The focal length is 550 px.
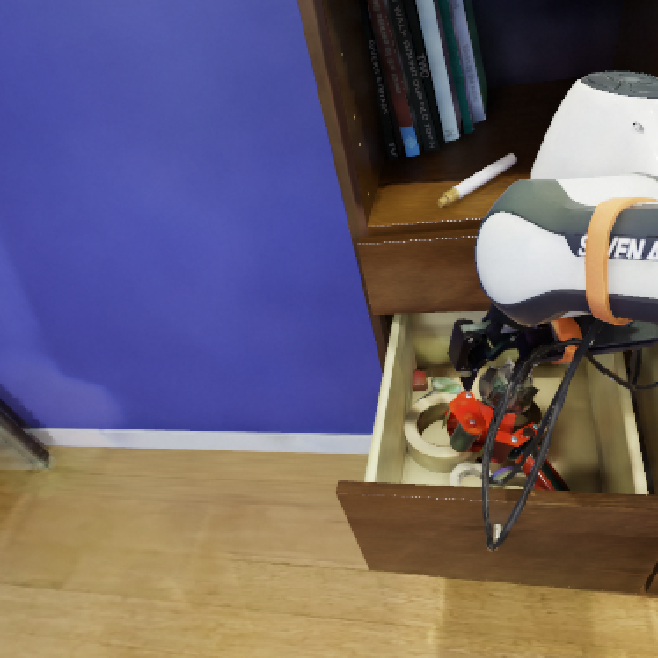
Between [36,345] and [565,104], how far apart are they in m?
1.66

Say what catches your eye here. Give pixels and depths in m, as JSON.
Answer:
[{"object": "books", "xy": [465, 21], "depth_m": 0.758}]

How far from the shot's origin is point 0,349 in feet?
5.72

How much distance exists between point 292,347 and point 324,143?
0.57 m

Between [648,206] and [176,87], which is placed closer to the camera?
[648,206]

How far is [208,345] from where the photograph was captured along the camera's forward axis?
1.54 m

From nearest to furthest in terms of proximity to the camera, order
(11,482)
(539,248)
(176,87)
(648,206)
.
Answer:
(648,206)
(539,248)
(176,87)
(11,482)

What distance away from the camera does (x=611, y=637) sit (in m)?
1.20

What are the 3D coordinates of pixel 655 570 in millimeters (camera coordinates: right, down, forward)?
(384, 285, 592)

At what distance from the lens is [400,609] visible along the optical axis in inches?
53.74

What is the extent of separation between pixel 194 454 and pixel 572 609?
1.29 meters

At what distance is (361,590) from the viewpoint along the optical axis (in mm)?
1427

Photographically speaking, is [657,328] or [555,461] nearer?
[657,328]

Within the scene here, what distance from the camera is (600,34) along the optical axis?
2.725 feet

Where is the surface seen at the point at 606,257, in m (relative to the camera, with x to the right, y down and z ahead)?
(0.151, -0.037, 0.296)

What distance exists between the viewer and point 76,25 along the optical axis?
3.334 feet

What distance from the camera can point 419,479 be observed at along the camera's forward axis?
0.78 meters

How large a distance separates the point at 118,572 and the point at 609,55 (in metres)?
1.76
